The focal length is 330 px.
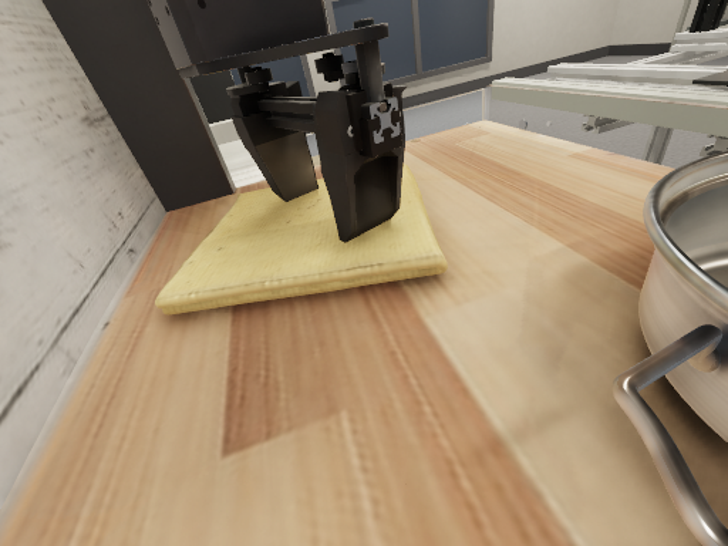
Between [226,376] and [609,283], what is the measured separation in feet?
0.383

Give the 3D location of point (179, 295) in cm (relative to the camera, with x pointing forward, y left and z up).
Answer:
(11.7, 6.6, -0.8)

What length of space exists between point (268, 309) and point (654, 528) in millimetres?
108

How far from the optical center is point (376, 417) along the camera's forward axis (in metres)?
0.077

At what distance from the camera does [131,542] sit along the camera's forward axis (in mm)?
65

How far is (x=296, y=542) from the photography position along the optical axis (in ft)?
0.198

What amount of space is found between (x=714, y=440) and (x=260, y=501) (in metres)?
0.089

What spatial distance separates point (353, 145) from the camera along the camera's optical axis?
3.78 inches

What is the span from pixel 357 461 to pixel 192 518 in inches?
1.39

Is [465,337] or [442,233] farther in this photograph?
[442,233]

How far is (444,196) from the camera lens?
0.538ft

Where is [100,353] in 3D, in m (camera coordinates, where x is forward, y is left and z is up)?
(0.114, 0.092, -0.028)

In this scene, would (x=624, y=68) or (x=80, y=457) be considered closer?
(x=80, y=457)

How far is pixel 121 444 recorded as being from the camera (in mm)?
83

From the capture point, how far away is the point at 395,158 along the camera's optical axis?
0.112 meters

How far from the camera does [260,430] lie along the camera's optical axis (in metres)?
0.080

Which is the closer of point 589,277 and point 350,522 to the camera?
point 350,522
